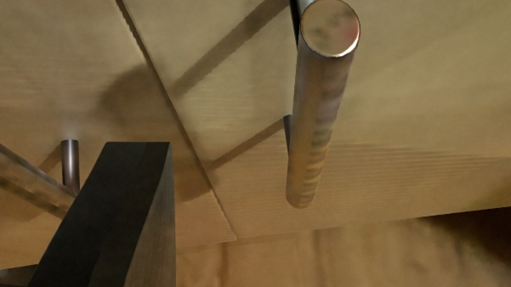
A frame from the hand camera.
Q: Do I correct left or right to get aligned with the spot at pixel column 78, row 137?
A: left
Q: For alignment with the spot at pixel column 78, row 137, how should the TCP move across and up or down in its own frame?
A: left: 8.8 centimeters, down: 6.0 centimeters
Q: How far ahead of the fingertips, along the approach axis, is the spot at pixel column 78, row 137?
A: 19.6 centimeters
